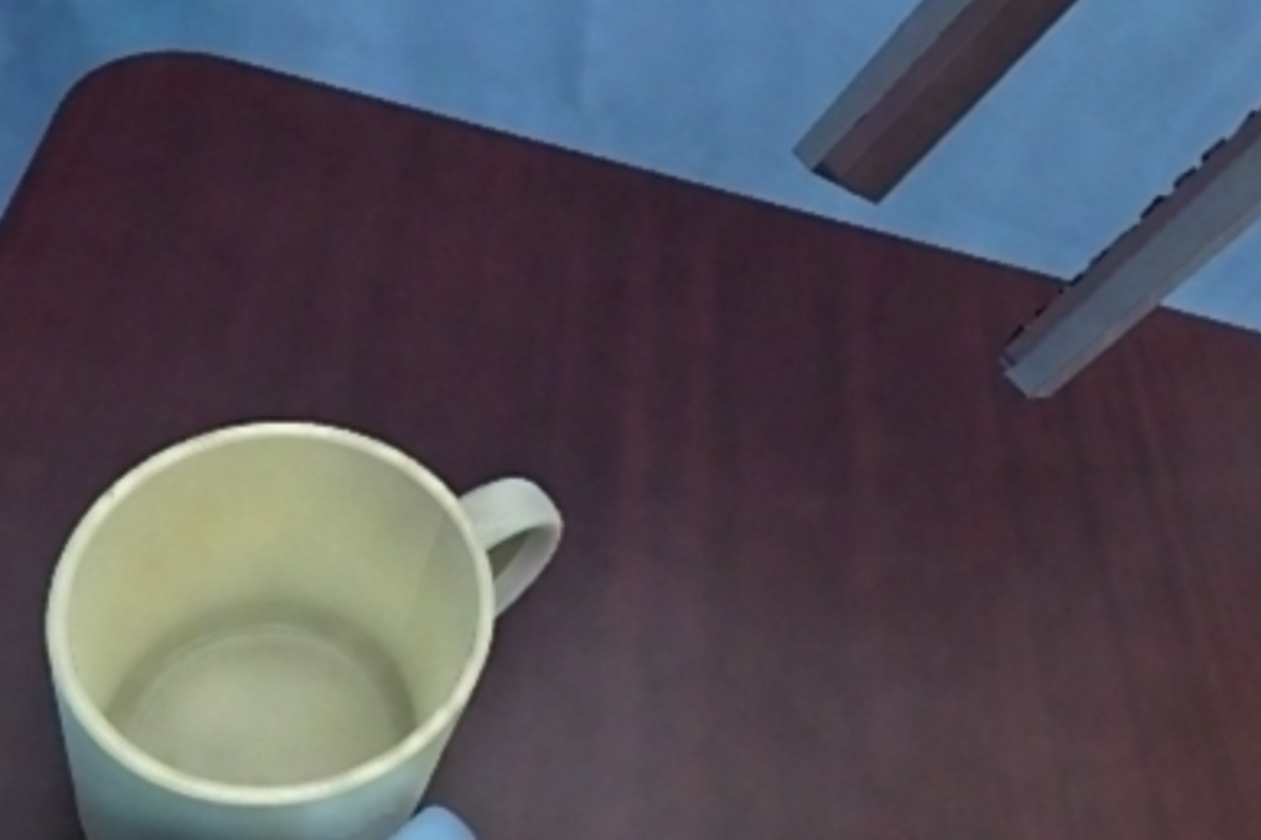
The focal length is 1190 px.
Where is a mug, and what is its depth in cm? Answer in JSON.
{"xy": [226, 682], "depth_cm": 30.6}
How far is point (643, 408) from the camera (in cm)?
41.6
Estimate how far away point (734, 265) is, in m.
0.475
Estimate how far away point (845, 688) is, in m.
0.381
